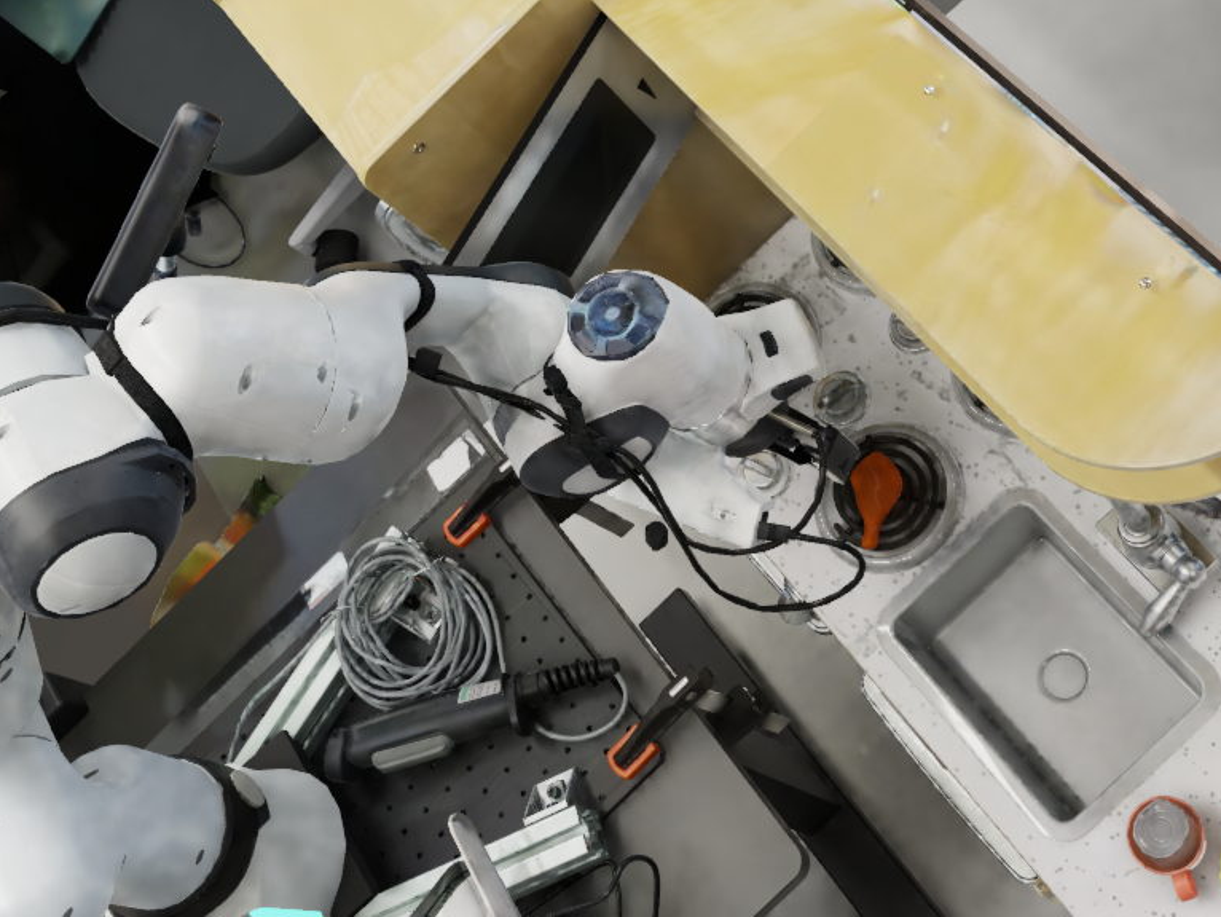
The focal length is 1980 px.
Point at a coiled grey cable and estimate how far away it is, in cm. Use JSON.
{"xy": [450, 586], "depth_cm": 165.9}
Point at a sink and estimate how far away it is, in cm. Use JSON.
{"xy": [993, 606], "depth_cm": 172.2}
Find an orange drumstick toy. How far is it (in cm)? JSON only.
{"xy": [875, 482], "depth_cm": 169.4}
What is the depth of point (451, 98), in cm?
151.3
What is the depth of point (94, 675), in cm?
273.0
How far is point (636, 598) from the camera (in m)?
2.428
